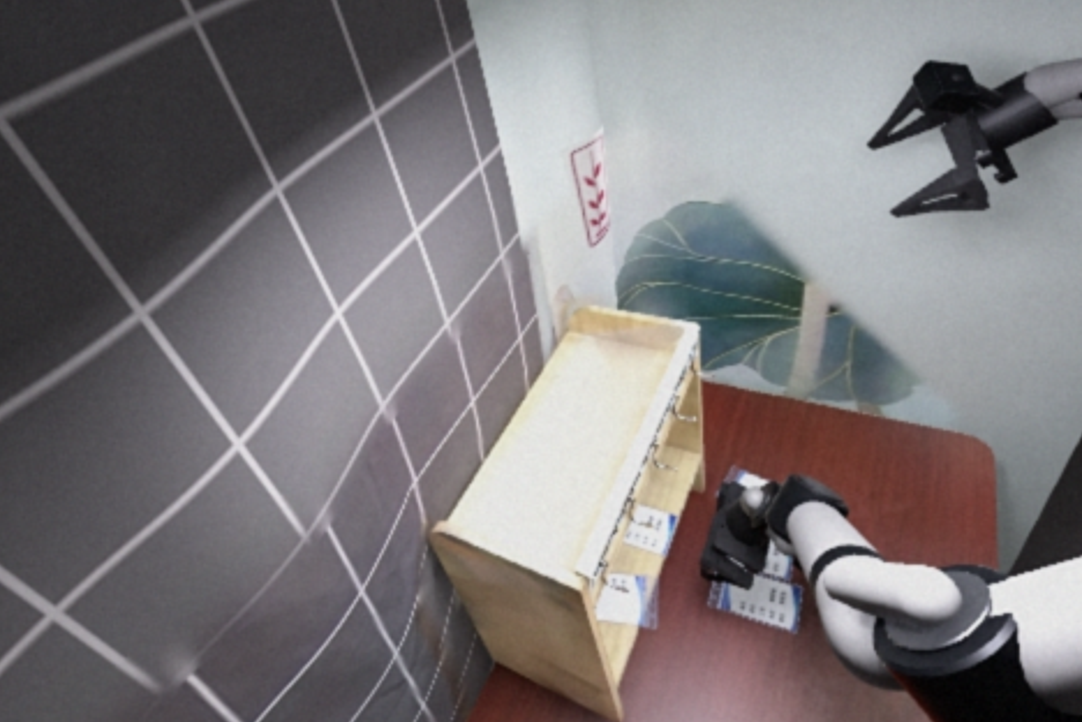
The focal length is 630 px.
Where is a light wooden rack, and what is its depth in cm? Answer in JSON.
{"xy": [643, 445], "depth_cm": 69.9}
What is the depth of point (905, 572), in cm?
37.6
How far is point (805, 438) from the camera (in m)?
1.086
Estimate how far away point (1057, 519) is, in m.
1.594
